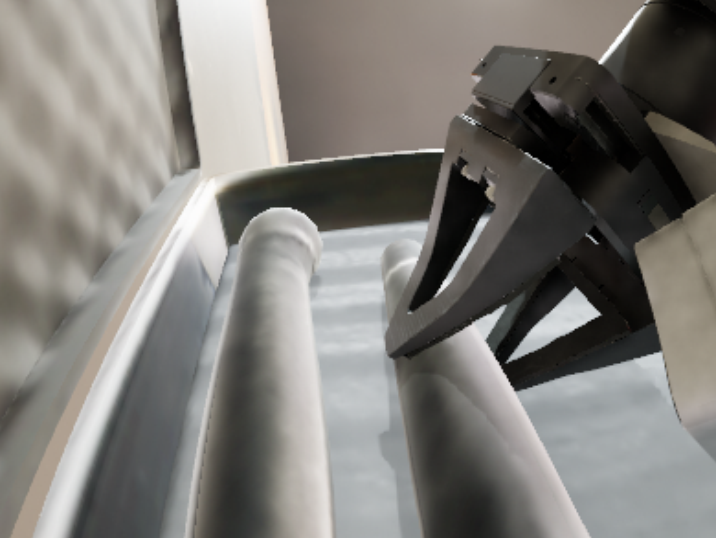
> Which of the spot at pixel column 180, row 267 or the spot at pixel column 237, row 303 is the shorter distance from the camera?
the spot at pixel column 237, row 303
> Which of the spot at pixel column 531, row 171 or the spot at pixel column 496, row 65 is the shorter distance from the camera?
the spot at pixel column 531, row 171
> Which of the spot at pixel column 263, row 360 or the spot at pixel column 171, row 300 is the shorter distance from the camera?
the spot at pixel column 263, row 360
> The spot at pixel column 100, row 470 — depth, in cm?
10.2 cm
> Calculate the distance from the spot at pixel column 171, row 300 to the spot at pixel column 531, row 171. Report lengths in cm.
16.0 cm
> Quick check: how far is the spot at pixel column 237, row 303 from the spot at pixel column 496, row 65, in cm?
13.1 cm
